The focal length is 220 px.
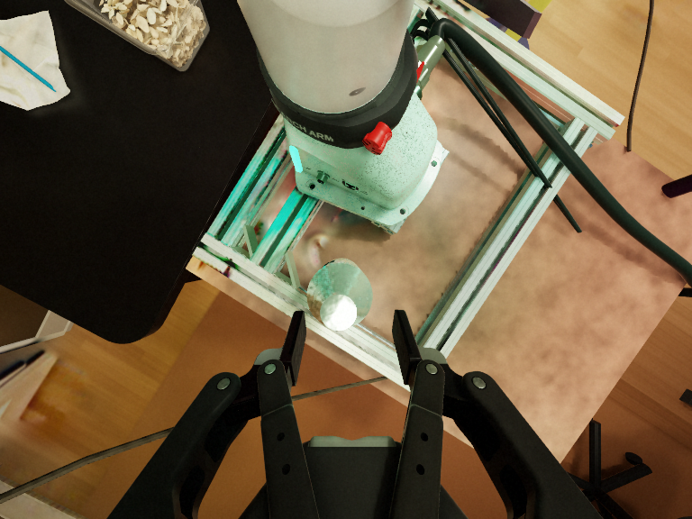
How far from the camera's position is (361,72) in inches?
5.52

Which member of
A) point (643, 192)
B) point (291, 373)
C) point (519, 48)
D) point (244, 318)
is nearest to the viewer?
point (291, 373)

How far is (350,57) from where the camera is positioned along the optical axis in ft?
0.414

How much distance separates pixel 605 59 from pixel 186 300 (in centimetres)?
242.0

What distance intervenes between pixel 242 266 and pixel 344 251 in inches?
6.16

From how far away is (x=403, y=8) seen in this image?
4.60 inches

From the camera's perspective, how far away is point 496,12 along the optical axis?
12.44 inches

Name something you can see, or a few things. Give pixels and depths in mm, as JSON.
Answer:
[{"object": "white napkin", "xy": [17, 40], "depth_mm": 388}]

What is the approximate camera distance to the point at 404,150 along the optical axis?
230 millimetres

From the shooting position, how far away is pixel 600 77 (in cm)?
108.9

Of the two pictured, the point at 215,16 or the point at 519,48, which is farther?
the point at 215,16

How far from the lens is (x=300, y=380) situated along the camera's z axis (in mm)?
1138

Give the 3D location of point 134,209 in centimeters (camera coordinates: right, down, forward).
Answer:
(-39.2, -9.3, 40.6)

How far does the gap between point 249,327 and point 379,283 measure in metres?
0.990

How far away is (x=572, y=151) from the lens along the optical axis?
12.00 inches

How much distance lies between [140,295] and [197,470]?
18.51 inches

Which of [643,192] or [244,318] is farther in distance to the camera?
[244,318]

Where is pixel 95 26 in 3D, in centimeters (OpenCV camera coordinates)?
(-44.8, -41.8, 39.2)
